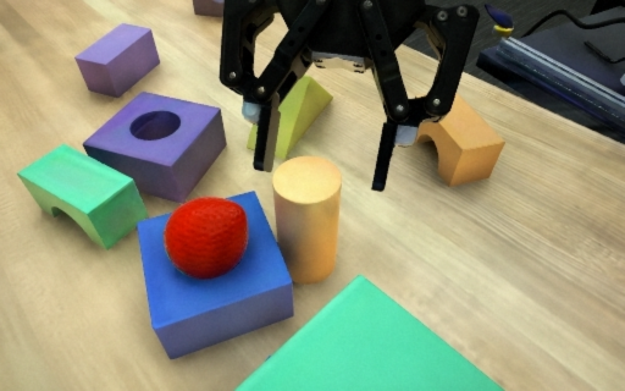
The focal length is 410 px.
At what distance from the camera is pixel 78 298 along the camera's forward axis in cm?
26.0

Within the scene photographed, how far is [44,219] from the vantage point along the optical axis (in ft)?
0.998

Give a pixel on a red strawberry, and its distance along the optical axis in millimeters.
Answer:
(199, 231), 211 millimeters

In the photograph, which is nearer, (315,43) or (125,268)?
(315,43)

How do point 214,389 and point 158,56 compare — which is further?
point 158,56

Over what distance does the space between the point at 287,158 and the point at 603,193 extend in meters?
0.255

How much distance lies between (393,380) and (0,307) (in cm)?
24.4

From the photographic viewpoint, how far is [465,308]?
258 mm

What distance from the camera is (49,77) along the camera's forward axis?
43.8cm

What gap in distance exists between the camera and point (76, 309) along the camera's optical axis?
25.5 centimetres

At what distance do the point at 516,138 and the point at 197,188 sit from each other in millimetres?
285

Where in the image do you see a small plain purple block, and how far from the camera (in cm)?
(115, 67), 39.8 cm

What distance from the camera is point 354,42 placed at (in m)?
0.226

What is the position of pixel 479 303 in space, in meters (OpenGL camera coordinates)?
(0.105, -0.068, -0.261)

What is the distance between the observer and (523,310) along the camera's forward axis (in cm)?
25.7

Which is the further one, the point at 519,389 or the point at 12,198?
the point at 12,198

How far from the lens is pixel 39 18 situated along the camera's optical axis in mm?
536

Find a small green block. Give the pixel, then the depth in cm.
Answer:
(98,191), 27.0 cm

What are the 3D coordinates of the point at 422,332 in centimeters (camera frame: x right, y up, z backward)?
(4.4, -5.5, -16.7)

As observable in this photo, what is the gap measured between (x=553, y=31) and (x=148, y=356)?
84.9 centimetres

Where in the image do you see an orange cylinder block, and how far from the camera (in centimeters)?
[313, 231], 23.0 centimeters
